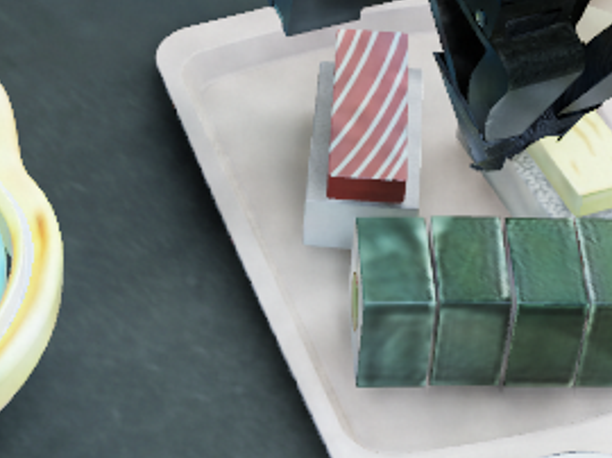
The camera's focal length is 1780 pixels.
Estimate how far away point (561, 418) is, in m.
0.53
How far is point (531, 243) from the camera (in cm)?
53.4
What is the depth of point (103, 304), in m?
0.56
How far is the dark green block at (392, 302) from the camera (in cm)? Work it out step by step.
Actual size ≈ 5.0 cm
Edge pixels: (392, 218), (392, 387)
Apparent size = 387 − 218 = 169 px
Distance = focal length × actual size / apparent size = 1780 × 5.0 / 169 = 52.7 cm
